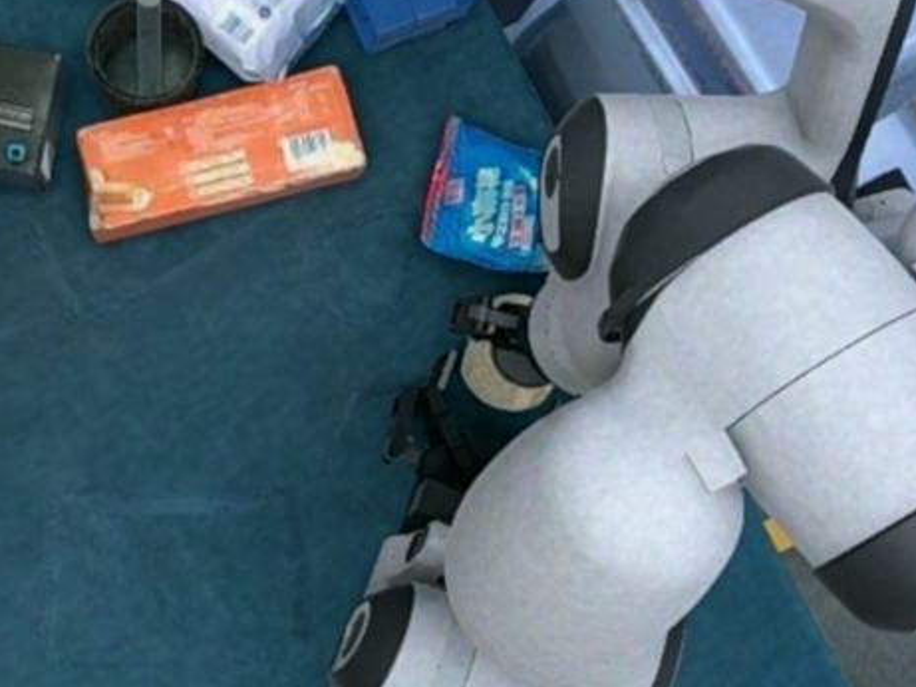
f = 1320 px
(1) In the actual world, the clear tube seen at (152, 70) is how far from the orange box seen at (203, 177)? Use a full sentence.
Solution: The Euclidean distance from the clear tube seen at (152, 70) to the orange box seen at (203, 177) measures 10 cm.
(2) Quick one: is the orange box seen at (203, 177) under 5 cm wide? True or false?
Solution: false
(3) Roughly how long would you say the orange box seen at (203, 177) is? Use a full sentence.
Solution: Based on the photo, the length of the orange box seen at (203, 177) is estimated at 22 cm.
